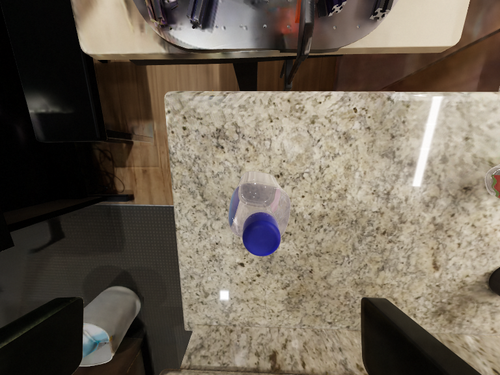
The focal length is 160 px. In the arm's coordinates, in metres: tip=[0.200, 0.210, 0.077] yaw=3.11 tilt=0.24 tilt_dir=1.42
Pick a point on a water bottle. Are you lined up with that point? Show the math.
Water bottle: at (271, 195)
Where the gripper would land: (243, 214)
Gap right in the image ≈ 0.027 m
Gap up in the image ≈ 0.016 m
Image right, in the arm's axes = (cos(yaw), sin(yaw)) = (cos(3.11), sin(3.11)) = (-1.000, 0.032)
Image up, in the arm's axes = (-sin(yaw), cos(yaw)) = (-0.032, -1.000)
Move = gap right × image right + gap up × image up = 0.027 × (-1.000, 0.032) + 0.016 × (-0.032, -1.000) = (-0.028, -0.015) m
Target = tip + move = (0.200, 0.210) + (-0.028, -0.015) = (0.172, 0.195) m
Distance to move = √((-0.028)² + (-0.015)²) = 0.032 m
Lined up (within 0.02 m)? 0.032 ≥ 0.02, so no
